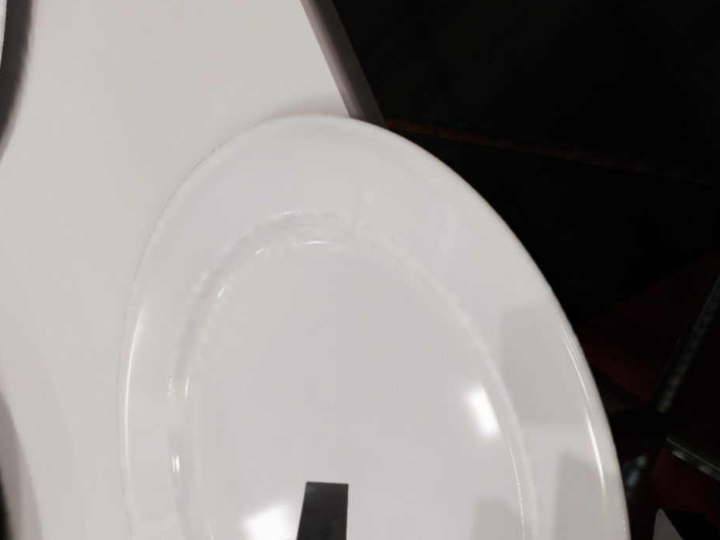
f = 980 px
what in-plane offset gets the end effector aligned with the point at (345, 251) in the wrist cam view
2.7 centimetres left, then 3.8 centimetres up.
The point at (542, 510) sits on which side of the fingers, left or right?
Right.
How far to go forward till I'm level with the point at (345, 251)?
Approx. 7.8 centimetres.
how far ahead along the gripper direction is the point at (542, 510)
Approx. 2.2 centimetres.
